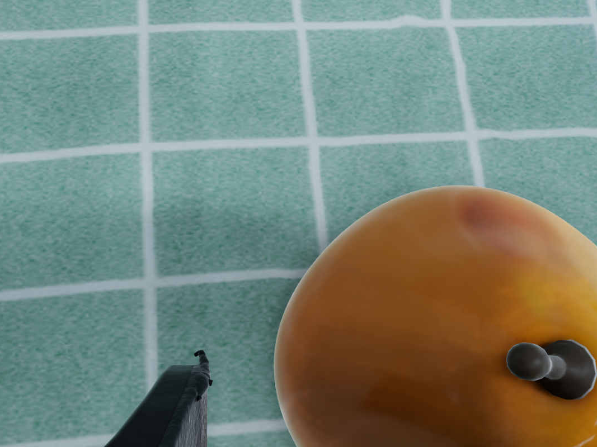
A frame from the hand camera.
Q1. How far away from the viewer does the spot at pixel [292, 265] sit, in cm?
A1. 18.3 centimeters

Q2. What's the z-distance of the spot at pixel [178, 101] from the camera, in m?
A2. 0.195 meters

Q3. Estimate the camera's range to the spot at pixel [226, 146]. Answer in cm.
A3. 19.2 centimeters

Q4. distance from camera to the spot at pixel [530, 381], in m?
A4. 0.091 meters

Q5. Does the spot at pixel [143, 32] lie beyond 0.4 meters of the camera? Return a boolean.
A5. false

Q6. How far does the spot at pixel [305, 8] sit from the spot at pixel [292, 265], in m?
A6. 0.083 meters

